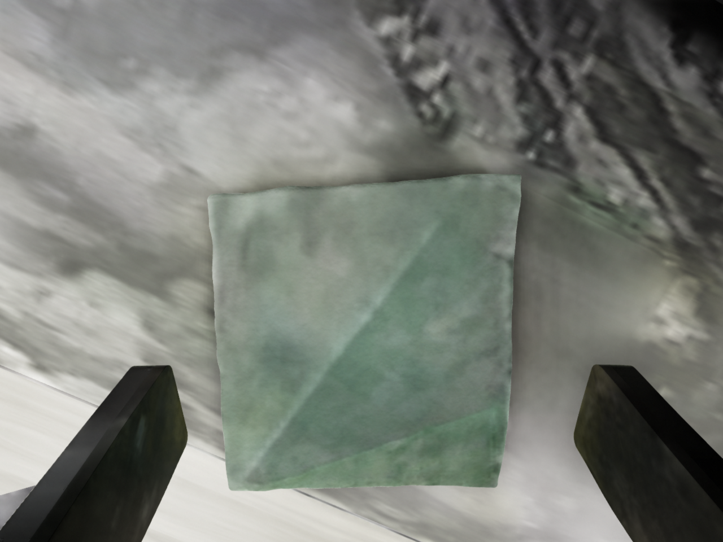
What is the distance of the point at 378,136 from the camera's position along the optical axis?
0.105 meters

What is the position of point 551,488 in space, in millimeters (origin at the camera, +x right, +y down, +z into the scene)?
(58, 66, 122)

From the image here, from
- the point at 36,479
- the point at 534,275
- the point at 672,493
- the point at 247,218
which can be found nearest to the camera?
the point at 672,493

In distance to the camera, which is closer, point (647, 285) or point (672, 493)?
point (672, 493)

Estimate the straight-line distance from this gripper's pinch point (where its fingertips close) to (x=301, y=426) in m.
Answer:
0.025

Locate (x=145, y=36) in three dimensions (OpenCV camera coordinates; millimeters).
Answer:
(-54, -59, 101)

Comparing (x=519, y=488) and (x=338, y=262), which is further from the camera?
(x=519, y=488)

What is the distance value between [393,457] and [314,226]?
60mm

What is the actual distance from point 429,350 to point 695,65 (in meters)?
0.100

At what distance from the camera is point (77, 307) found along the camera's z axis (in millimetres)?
112

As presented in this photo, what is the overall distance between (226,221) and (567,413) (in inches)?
4.30

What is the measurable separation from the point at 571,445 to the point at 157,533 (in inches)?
53.61

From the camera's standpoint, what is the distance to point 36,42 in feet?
0.331

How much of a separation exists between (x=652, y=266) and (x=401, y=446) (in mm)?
84

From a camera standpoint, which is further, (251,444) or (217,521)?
(217,521)

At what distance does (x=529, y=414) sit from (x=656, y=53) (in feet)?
0.335

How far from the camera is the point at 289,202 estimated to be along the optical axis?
89mm

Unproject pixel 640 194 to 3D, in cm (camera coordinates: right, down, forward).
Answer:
(7.5, -2.1, 10.8)

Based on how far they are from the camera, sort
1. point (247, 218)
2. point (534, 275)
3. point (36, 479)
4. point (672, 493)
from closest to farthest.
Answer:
1. point (672, 493)
2. point (247, 218)
3. point (534, 275)
4. point (36, 479)

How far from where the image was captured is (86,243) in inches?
4.30

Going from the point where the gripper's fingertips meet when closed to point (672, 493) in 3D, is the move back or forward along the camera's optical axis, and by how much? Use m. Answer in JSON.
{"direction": "back", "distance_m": 0.036}

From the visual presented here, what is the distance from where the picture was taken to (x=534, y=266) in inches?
4.37

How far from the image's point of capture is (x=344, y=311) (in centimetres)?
9.4

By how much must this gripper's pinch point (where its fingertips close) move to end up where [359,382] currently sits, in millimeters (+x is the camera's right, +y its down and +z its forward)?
(-5, 4, 0)

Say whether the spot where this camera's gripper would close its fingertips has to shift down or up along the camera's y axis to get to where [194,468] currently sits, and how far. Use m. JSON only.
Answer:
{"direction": "down", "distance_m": 0.513}

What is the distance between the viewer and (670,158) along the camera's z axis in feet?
0.349

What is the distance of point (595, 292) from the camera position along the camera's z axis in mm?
112
